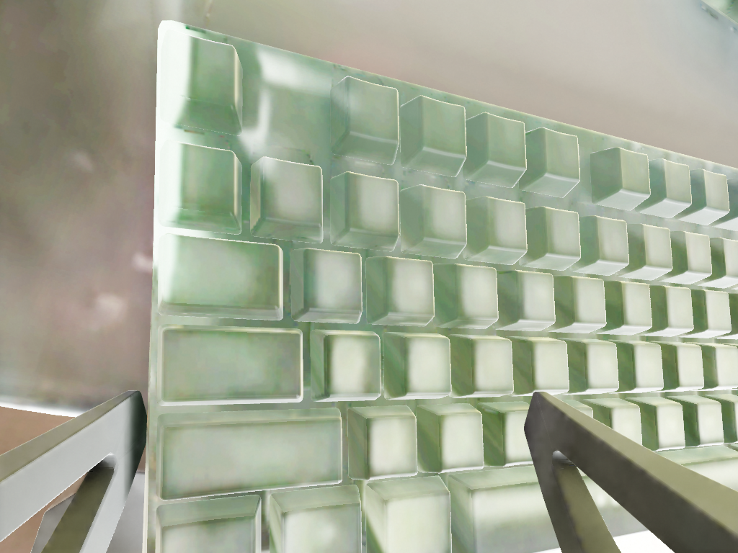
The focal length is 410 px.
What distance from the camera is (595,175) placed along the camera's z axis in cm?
13.8

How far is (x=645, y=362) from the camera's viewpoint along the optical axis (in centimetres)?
13.3

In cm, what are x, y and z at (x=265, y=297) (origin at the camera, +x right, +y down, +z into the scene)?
(-2.4, 0.5, 9.3)

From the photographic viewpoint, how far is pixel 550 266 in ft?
0.422

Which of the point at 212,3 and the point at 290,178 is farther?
the point at 212,3

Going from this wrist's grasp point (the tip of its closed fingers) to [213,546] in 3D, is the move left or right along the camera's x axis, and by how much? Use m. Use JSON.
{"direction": "left", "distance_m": 0.027}

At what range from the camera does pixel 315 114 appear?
0.353 feet

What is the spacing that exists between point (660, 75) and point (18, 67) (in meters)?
0.247

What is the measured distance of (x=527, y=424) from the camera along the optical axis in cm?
11.0

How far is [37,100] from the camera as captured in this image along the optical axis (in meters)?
0.106

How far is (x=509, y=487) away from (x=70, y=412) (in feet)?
0.386

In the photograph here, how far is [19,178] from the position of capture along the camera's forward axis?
10.3 centimetres

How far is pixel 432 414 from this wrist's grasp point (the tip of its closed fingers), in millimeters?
24

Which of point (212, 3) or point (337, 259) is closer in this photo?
point (337, 259)

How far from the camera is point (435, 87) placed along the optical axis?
0.485 feet

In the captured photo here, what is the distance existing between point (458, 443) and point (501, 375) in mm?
22

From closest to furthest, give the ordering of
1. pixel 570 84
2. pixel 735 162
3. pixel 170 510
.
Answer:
pixel 170 510, pixel 570 84, pixel 735 162

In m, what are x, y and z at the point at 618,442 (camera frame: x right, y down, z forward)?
(0.048, 0.032, 0.078)

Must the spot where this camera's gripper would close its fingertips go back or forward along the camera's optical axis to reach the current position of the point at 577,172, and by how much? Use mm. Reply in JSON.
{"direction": "forward", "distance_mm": 18}

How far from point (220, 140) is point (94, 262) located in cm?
4.7

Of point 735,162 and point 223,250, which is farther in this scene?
point 735,162

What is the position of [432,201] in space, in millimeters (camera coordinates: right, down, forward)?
(17, -20, 109)

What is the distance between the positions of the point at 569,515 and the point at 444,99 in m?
0.113

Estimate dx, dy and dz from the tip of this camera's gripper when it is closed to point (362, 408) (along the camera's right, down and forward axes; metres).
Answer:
(0.005, 0.000, 0.001)

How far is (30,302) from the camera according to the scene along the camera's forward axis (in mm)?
101

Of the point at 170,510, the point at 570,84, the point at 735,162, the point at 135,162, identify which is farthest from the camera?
the point at 735,162

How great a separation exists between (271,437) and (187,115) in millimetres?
76
